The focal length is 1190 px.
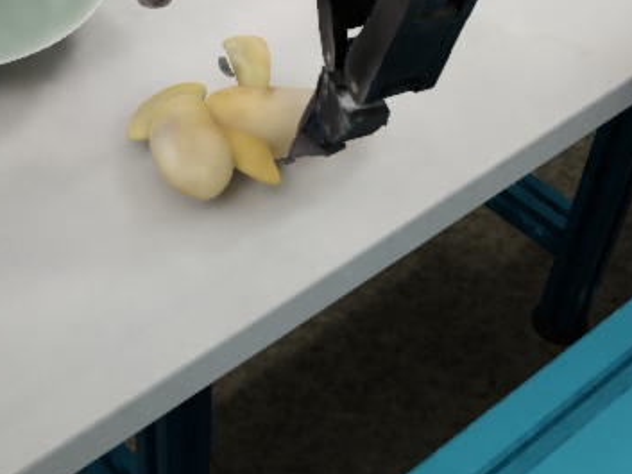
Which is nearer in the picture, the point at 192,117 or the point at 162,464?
the point at 192,117

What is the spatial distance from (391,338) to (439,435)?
0.471 ft

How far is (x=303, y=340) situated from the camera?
4.688 ft

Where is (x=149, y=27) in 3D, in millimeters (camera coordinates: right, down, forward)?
(-87, -110, 620)

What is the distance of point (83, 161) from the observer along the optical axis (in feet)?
1.79

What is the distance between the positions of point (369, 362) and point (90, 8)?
905 mm

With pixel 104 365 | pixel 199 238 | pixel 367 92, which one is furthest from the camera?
pixel 199 238

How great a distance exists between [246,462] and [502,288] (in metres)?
0.41

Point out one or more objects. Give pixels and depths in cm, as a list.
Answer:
- yellow toy (224,120): 52.4 cm

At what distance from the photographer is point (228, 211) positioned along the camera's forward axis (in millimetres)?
531

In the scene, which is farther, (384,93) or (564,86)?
(564,86)

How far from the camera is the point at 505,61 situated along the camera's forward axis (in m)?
0.62

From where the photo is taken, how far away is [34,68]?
1.938ft

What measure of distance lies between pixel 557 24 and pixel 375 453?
76.9 centimetres

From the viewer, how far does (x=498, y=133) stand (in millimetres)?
581

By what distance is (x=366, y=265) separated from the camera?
53.1cm

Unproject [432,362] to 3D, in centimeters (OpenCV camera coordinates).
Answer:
(13.6, 14.8, 142.2)

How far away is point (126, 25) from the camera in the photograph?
62.0 centimetres
